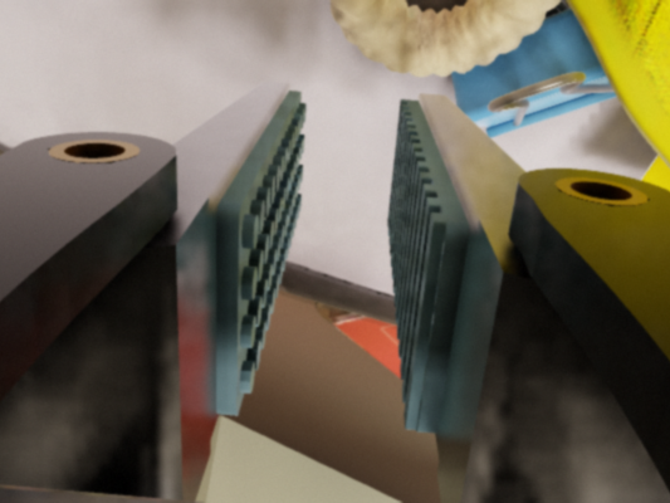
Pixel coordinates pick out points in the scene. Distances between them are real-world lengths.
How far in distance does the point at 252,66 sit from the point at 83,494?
150mm

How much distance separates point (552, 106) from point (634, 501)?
12.6 cm

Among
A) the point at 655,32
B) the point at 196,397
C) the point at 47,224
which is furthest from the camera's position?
the point at 655,32

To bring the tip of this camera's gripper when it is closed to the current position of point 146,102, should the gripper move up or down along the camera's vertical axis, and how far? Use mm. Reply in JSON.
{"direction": "up", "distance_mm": 24}

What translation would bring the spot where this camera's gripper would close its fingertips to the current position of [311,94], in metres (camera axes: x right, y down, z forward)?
(-0.008, -0.025, 0.056)

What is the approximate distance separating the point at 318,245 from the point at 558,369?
183 mm

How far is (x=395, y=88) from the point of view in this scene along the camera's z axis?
165 mm

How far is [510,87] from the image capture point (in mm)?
142

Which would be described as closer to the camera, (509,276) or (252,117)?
(509,276)

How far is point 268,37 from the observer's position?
0.15 meters

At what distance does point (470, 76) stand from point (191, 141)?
9.3 centimetres

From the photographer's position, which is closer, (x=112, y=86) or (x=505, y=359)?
(x=505, y=359)

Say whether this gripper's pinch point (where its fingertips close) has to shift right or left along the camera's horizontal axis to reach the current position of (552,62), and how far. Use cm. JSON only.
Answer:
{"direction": "right", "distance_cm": 4.3}

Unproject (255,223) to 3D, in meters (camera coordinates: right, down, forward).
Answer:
(-0.007, -0.003, 0.059)

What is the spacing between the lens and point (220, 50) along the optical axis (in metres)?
0.16

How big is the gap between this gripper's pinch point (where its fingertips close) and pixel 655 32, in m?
0.06

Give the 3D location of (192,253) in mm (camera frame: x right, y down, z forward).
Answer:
(-10, 0, 49)

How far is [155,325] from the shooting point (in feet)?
0.15

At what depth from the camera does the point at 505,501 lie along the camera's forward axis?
0.05 meters

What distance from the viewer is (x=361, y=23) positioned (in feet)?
0.43

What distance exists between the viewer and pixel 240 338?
6.3 centimetres

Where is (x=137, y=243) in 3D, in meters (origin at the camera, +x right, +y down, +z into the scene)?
(-0.012, -0.001, 0.040)

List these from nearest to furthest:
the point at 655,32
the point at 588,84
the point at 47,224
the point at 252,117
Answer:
the point at 47,224
the point at 252,117
the point at 655,32
the point at 588,84

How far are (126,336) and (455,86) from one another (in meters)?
0.12

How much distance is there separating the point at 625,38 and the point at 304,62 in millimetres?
73

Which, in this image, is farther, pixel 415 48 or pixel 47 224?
pixel 415 48

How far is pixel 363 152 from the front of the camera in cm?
18.5
